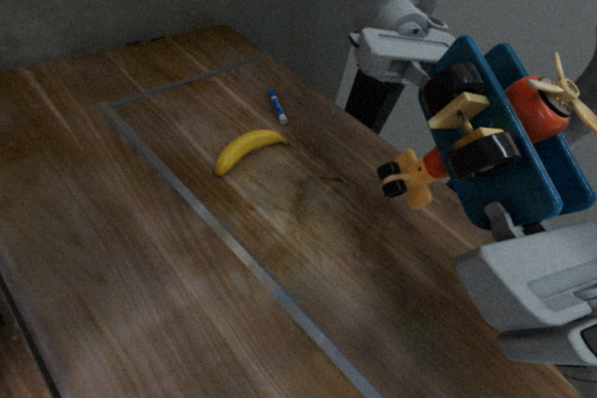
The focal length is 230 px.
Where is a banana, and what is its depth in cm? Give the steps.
Pixel: (232, 158)
Edge pixels: (215, 162), (279, 134)
Span in the image = sqrt((279 - 215)^2 + (162 - 134)^2) = 70 px
Actual span ≈ 15.6 cm
Depth = focal length * actual span / span in the image = 230 * 15.6 / 70 = 51.3 cm
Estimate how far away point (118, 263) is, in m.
0.361
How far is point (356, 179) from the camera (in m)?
0.533
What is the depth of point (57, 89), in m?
0.522
